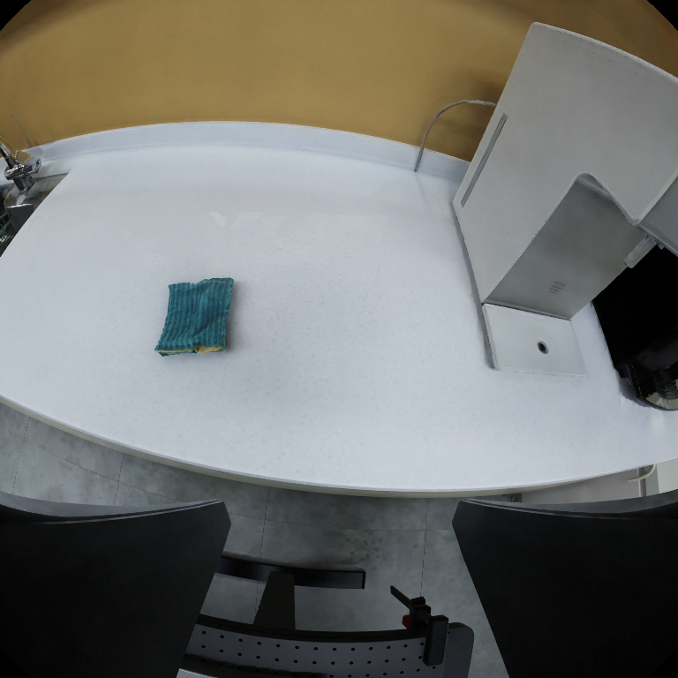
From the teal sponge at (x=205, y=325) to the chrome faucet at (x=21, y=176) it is 768 millimetres.
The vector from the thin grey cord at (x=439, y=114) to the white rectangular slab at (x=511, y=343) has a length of 419 millimetres.
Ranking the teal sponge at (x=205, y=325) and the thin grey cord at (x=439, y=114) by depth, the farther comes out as the thin grey cord.
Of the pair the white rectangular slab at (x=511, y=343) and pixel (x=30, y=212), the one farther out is pixel (x=30, y=212).
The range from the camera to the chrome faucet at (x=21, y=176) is 423 millimetres.
